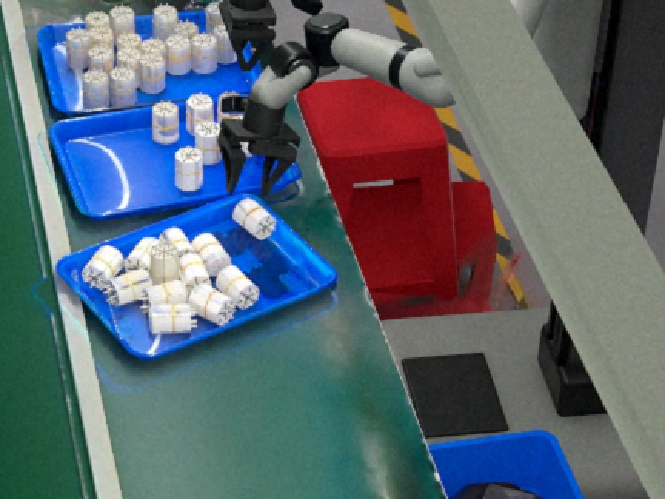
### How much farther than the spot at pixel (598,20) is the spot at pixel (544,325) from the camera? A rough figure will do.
By about 0.6 m.

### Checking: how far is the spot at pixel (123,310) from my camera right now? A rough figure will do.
Around 2.8 m.

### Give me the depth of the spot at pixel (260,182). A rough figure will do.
It's about 3.1 m away.

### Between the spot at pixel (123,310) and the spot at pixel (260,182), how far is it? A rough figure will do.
I get 0.4 m.

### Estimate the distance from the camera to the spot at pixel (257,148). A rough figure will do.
Around 2.9 m.

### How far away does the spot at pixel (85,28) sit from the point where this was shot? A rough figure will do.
Close to 3.4 m.

